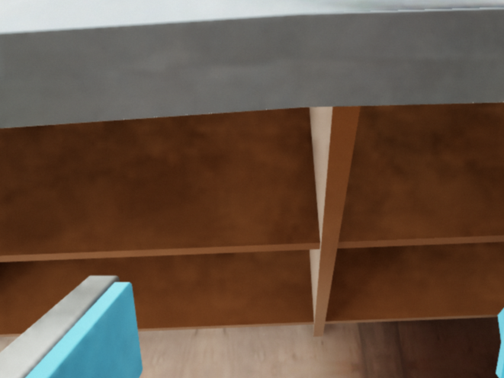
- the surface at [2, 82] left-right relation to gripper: left
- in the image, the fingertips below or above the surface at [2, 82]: below
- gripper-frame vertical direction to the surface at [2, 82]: up
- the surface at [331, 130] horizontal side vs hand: right
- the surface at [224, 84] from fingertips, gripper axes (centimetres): left 2.6, up 4.9, forward 5.0
